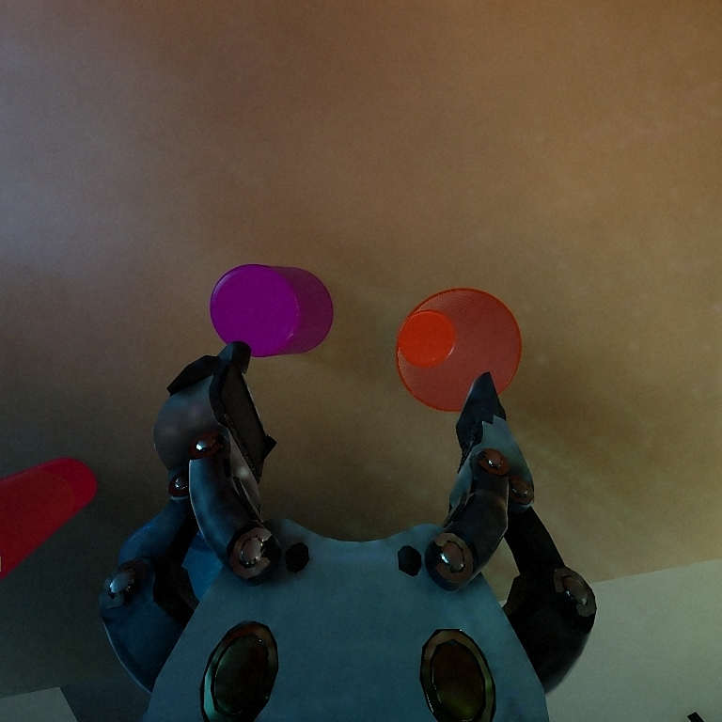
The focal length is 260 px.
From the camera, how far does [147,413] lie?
0.26m

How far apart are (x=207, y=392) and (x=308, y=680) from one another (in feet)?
0.23

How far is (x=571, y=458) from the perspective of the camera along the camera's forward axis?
0.27 metres

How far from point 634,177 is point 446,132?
161 millimetres

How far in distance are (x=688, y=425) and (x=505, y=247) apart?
0.26 metres

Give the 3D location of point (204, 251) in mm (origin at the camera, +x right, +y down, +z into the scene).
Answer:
(-137, -96, 228)

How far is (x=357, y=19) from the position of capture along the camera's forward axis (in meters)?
0.20

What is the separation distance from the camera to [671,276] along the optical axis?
23.1cm

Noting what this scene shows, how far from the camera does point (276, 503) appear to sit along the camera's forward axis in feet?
0.90

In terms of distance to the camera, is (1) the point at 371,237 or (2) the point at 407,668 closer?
(2) the point at 407,668

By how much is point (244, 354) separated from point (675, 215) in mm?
356

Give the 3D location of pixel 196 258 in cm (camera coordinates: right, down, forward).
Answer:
(-14.4, -9.0, 22.9)

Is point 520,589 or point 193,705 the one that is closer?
point 193,705

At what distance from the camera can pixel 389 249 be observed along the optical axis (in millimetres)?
228

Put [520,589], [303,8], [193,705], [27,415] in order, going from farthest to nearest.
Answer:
[27,415]
[303,8]
[520,589]
[193,705]

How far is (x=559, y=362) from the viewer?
246mm

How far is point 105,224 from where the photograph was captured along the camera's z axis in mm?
224
